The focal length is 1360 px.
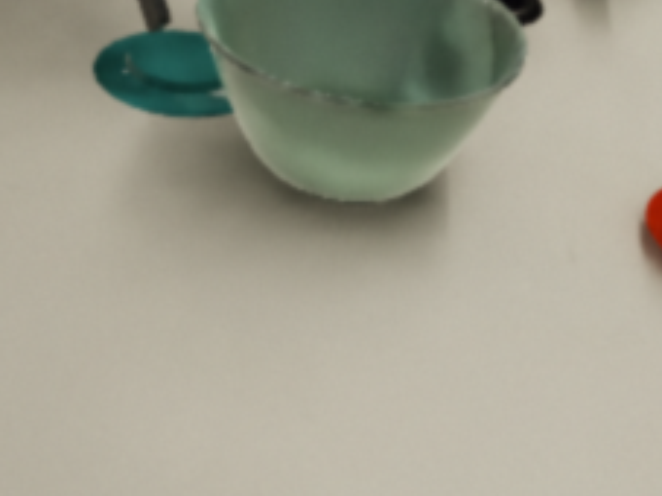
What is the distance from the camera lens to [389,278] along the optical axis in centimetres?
66.7

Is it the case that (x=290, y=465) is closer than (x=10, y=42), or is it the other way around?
(x=290, y=465)

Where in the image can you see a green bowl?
[287, 33]

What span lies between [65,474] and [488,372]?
0.192 metres

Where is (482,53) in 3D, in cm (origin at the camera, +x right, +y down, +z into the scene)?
(8.1, -10.5, 73.0)

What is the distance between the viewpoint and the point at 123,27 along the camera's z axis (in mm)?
838

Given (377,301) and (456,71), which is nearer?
(377,301)

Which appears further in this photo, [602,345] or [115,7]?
[115,7]

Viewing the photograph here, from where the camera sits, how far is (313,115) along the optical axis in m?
0.641

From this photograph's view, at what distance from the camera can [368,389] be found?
0.601 metres

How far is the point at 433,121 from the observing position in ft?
2.118

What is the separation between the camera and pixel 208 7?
68.9cm

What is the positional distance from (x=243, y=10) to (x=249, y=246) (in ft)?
0.452

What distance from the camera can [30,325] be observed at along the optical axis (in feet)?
2.004

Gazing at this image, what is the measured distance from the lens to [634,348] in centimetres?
64.4

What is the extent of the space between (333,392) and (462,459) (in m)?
0.065

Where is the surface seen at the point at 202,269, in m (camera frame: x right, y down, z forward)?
(-0.060, 0.010, 0.656)

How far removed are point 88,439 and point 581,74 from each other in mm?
440
